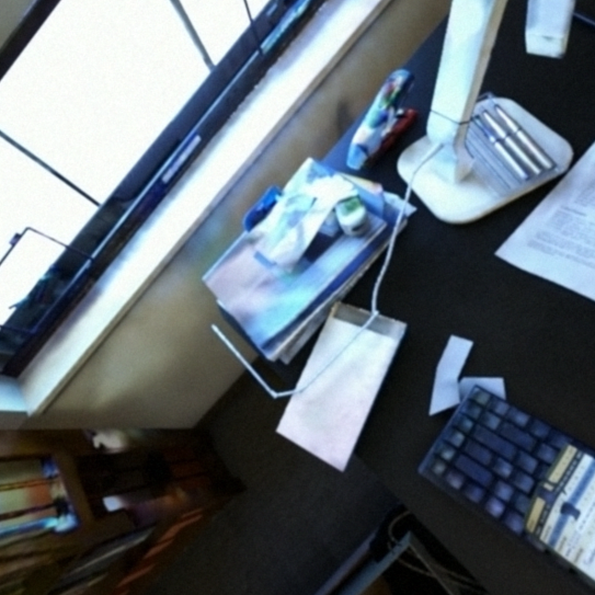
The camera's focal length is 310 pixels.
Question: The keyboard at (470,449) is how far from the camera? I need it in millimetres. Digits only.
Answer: 357

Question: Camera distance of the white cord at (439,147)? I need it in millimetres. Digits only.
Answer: 455

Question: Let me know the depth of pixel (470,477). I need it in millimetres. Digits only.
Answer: 345

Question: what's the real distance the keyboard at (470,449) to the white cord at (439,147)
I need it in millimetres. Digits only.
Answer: 375

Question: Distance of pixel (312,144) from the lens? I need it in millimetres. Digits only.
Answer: 766

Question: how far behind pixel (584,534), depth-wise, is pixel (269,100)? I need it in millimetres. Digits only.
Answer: 368

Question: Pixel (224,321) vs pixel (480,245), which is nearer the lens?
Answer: pixel (480,245)

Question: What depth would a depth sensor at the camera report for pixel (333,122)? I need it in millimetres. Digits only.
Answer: 775

